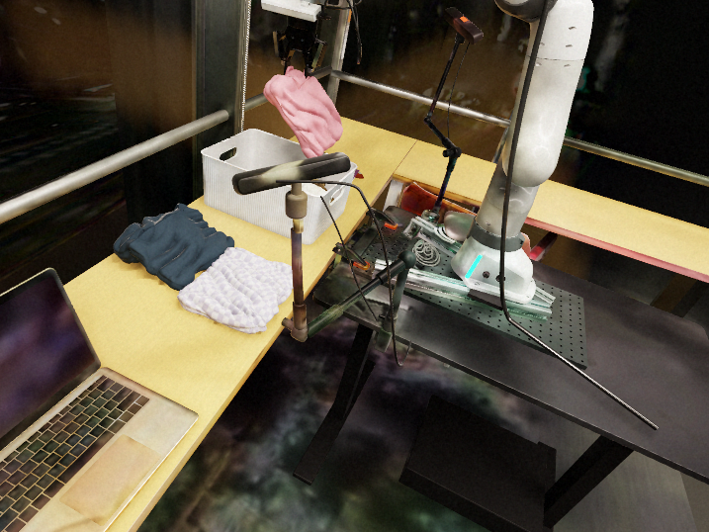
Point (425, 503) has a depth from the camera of 1524 mm.
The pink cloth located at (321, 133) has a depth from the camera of 1236 mm.
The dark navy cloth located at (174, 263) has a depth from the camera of 1027 mm.
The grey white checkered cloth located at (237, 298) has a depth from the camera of 981 mm.
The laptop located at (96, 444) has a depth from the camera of 685 mm.
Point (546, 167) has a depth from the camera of 935 mm.
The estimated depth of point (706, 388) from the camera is 1140 mm.
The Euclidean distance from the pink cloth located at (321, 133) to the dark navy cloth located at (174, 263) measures 522 mm.
